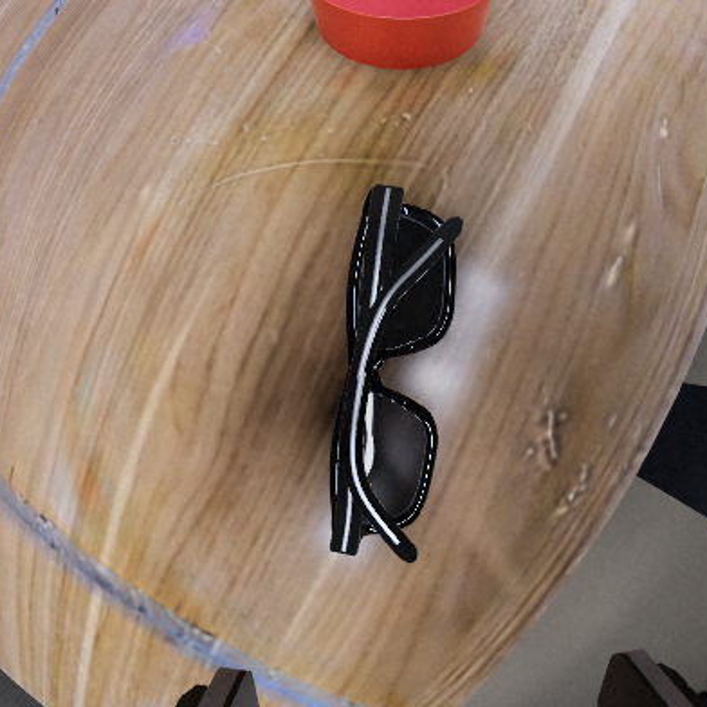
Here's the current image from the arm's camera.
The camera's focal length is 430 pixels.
Input: How far does the TCP still need to travel forward to reach the level of point (440, 83)?
Output: 88 mm
Input: If I want the fingers aimed exactly at the black glasses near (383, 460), how do I shift them without going forward?
Output: left by 13 mm, up by 36 mm
Input: How far should I advance the hand so its fingertips are level with the black glasses?
Output: 95 mm
Input: Tell me the horizontal and vertical moves to align the end effector with point (440, 83).
Output: right by 13 mm, up by 208 mm
Input: Does the extended centerline of the gripper come within 40 mm of point (453, 630)?
Output: no
